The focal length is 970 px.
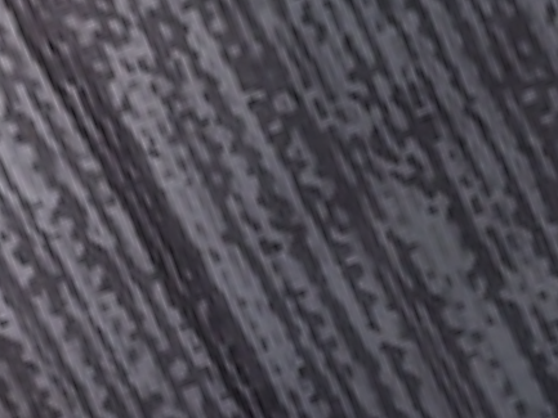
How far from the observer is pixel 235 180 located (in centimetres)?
10.2

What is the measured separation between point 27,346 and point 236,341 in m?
0.022

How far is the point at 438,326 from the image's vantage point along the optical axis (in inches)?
4.09

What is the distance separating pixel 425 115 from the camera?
10.1 centimetres

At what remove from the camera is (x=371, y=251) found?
4.04 inches

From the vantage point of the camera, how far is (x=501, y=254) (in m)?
0.103

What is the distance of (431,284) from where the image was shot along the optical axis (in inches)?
4.07

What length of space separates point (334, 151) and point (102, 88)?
0.025 m

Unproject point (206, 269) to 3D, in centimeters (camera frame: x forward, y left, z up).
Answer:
(10.2, 0.8, -0.6)

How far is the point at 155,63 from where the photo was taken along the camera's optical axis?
0.100 metres

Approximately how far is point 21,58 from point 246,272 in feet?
0.106

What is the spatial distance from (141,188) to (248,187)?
0.037ft

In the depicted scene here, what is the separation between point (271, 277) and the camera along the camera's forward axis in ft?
0.337

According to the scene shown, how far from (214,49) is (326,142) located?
1.5 centimetres

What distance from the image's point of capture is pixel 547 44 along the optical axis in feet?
0.332

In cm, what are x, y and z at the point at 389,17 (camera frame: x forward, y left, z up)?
(10.0, -1.1, 2.0)

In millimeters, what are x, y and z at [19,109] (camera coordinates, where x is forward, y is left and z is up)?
(100, 27, 10)
